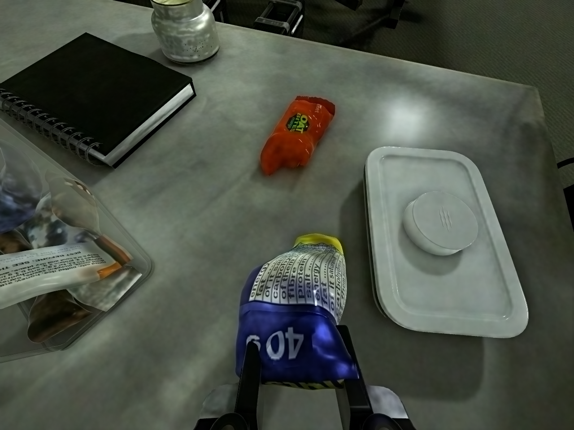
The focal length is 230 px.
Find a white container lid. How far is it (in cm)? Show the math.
Position in the image: (420, 201)
Edges: (436, 150), (453, 334)
Apparent span = √((453 − 436)² + (334 − 150)²) = 185 px
True span ≈ 15.9 cm
Distance from the camera = focal length × true span / apparent span = 230 × 15.9 / 185 = 19.8 cm
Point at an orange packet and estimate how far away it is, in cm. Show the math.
Position in the image: (300, 119)
Edges: (276, 125), (314, 148)
Apparent span = √((314 − 276)² + (148 − 125)²) = 44 px
True span ≈ 4.7 cm
Distance from the camera = focal length × true span / apparent span = 230 × 4.7 / 44 = 24.6 cm
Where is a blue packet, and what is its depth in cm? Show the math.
Position in the image: (288, 317)
Edges: (282, 254), (299, 388)
Apparent span = √((299 − 282)² + (388 − 254)²) = 135 px
True span ≈ 6.5 cm
Distance from the camera = focal length × true span / apparent span = 230 × 6.5 / 135 = 11.1 cm
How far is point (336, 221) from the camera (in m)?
0.22
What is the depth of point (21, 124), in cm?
26.0
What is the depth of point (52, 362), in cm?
16.5
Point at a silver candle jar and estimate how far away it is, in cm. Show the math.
Position in the image: (171, 22)
Edges: (154, 32), (217, 32)
Apparent span = 217 − 154 = 63 px
True span ≈ 7.7 cm
Distance from the camera = focal length × true span / apparent span = 230 × 7.7 / 63 = 28.1 cm
